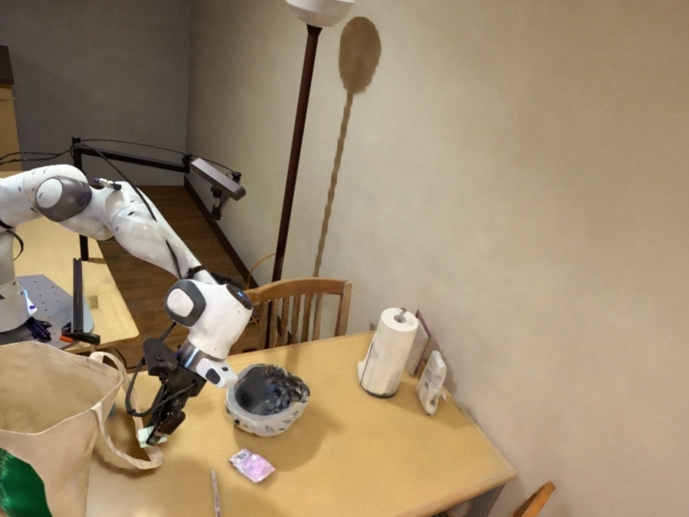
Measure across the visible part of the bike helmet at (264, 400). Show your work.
Physical size ≈ 21.0 cm
Opposite edges: (245, 430), (285, 370)
Size in the image = √((285 − 245)² + (430 − 370)²) = 72 px
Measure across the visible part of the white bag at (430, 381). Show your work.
Physical size ≈ 20.3 cm
Opposite edges: (430, 354), (430, 415)
Size in the image = 415 − 354 = 61 px
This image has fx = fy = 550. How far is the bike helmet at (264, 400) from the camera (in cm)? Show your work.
Distance = focal length × physical size ÷ size in the image = 550 × 21.0 ÷ 72 = 160.4 cm
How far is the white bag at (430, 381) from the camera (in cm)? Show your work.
Distance = focal length × physical size ÷ size in the image = 550 × 20.3 ÷ 61 = 183.0 cm
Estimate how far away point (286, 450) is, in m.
1.541
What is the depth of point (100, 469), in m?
1.351
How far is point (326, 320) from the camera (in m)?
2.660
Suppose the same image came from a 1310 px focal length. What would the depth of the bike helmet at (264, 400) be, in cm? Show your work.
Distance = focal length × physical size ÷ size in the image = 1310 × 21.0 ÷ 72 = 382.1 cm
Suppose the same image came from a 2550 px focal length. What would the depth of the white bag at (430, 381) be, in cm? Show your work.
Distance = focal length × physical size ÷ size in the image = 2550 × 20.3 ÷ 61 = 848.6 cm
